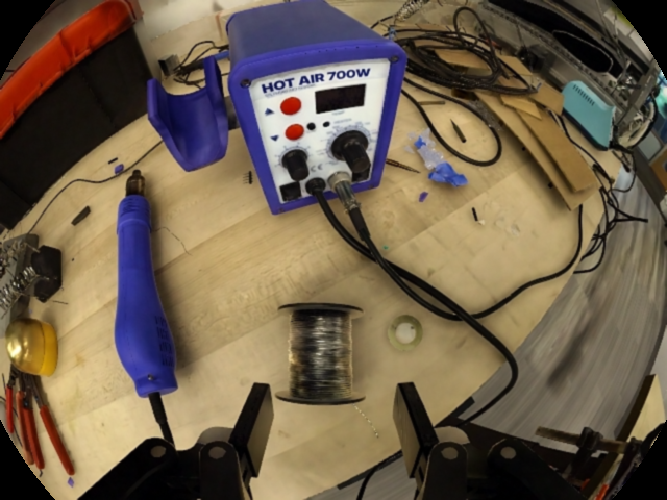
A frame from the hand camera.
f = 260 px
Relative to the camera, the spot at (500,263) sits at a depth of 8 inches.
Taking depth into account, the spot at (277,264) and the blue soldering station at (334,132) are 4 inches apart.
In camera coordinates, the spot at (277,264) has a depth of 8 inches.
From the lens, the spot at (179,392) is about 6 inches away.
